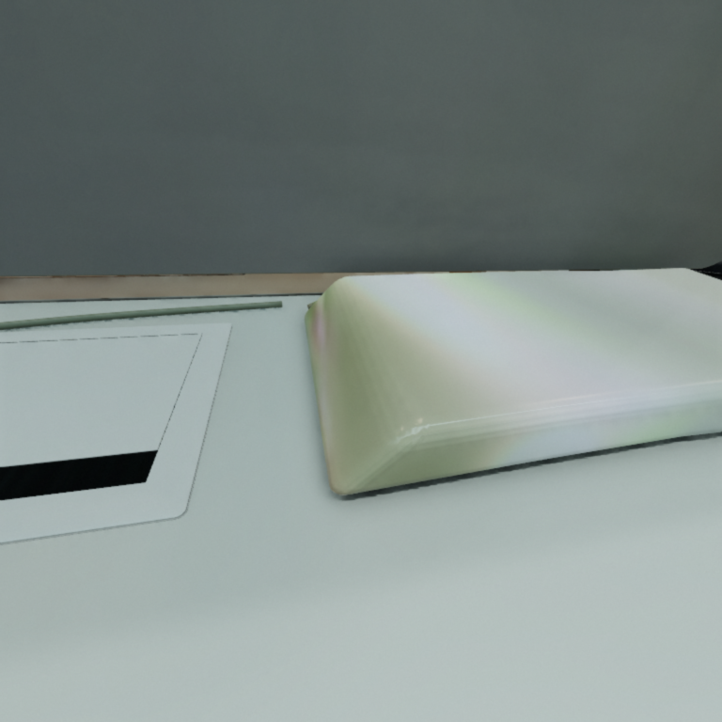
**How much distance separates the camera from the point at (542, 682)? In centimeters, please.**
7.0

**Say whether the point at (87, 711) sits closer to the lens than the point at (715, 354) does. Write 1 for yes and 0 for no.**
1

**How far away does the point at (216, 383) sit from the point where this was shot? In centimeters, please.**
14.4

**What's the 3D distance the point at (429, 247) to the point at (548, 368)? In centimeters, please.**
12.9

